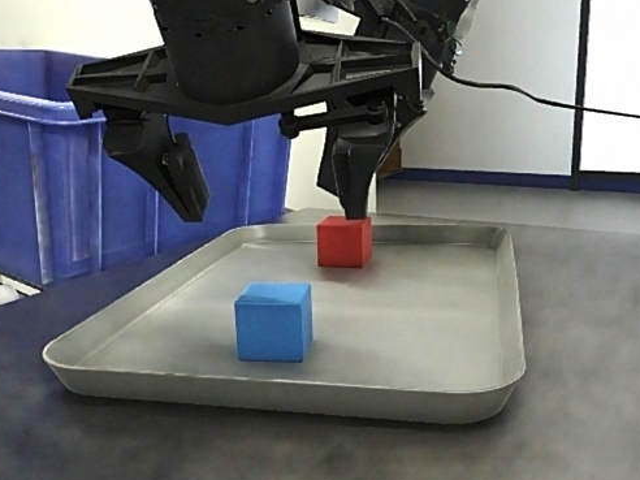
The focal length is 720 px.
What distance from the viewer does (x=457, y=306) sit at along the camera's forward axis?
19.00 inches

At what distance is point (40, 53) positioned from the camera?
105.7 cm

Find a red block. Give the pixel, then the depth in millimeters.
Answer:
(333,241), 582 millimeters

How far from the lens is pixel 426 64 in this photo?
52.7cm

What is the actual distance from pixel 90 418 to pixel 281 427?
9.5 centimetres

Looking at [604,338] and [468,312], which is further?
[468,312]

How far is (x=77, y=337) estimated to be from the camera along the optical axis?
41.5cm

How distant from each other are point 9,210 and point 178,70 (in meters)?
0.392

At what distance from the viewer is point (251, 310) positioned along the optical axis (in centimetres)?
39.3

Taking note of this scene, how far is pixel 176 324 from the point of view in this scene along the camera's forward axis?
18.33 inches

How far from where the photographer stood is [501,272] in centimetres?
54.0

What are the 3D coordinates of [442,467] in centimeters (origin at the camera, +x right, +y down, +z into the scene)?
(5.0, 9.3, 29.3)

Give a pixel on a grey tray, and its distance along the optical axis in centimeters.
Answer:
(455, 346), 41.3 centimeters

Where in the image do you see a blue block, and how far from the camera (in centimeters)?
[267,334], 39.5 centimeters

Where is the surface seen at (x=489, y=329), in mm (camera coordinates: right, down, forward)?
(103, 55, 438)

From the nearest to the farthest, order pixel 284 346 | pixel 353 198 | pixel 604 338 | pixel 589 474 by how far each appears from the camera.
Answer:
pixel 589 474
pixel 353 198
pixel 284 346
pixel 604 338

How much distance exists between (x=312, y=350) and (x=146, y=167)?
140mm

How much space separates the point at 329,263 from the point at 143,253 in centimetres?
20.1

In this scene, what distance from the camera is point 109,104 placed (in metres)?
0.338

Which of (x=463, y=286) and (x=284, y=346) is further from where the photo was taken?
(x=463, y=286)
